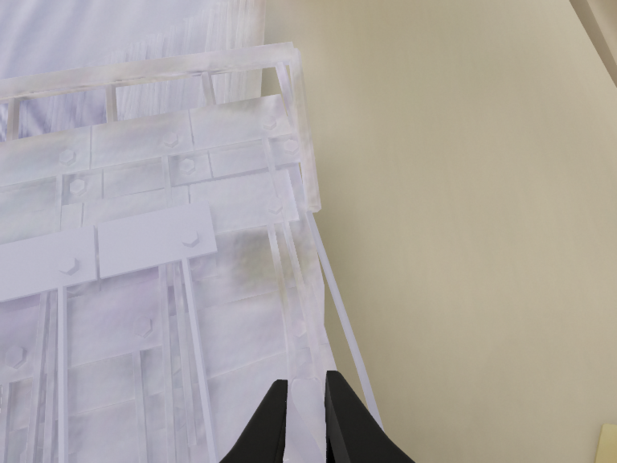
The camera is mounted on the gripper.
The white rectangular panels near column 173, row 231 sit 14.9 centimetres from the camera.
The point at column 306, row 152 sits 16.9 centimetres from the camera.
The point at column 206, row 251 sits 14.5 centimetres from the camera.
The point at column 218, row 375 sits 13.0 centimetres from the camera.
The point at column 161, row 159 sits 16.7 centimetres from the camera.
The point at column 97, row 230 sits 15.2 centimetres from the camera.
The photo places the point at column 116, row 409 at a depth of 12.9 centimetres.
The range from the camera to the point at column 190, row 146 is 17.0 centimetres.
